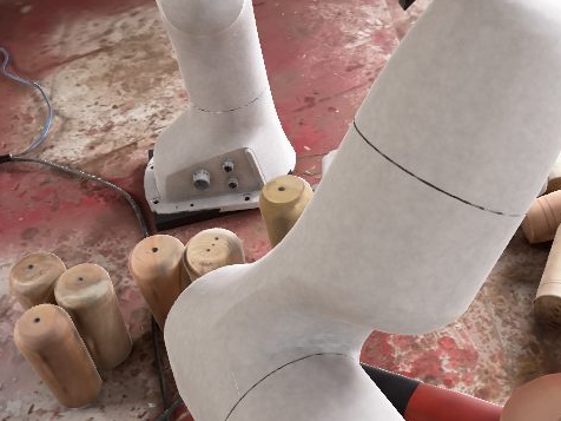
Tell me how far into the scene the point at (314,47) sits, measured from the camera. approximately 1.525 meters
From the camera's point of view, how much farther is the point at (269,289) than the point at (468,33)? approximately 0.083 meters
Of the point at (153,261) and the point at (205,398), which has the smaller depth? the point at (205,398)
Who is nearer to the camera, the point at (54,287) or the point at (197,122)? the point at (54,287)
